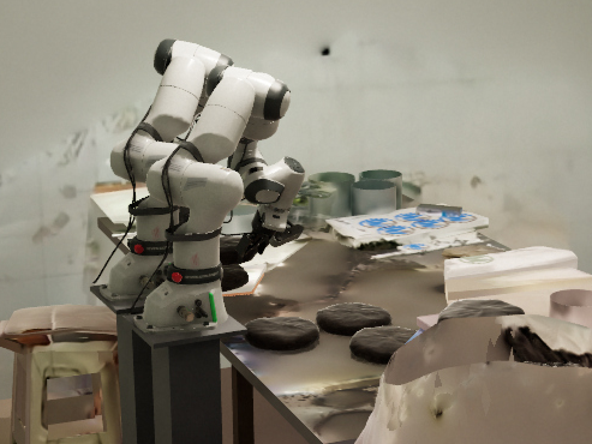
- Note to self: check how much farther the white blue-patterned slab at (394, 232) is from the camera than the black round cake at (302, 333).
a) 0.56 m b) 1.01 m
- b) 1.01 m
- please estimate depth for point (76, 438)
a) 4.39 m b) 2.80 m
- a) 4.39 m
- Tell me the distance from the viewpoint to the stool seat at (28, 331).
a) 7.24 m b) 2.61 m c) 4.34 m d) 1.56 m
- c) 4.34 m
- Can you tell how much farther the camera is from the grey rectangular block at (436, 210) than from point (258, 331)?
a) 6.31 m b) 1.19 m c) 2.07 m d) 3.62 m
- b) 1.19 m
